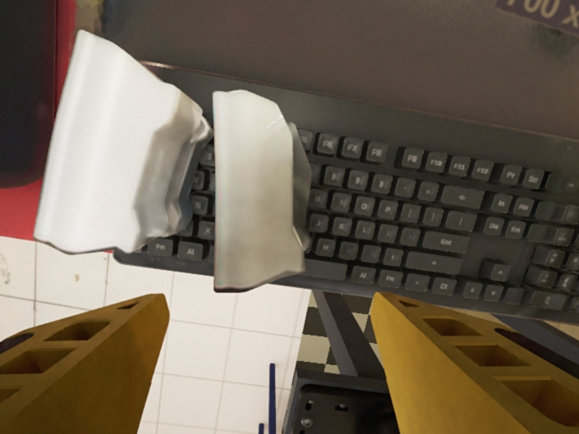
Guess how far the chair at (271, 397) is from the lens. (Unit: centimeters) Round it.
97 centimeters
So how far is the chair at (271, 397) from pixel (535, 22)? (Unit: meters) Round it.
1.23 meters
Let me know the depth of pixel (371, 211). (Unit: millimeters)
187 millimeters
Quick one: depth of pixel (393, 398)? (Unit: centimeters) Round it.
8 centimeters
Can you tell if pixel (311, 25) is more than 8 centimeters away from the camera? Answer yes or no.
yes
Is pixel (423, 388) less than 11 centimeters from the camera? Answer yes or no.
yes
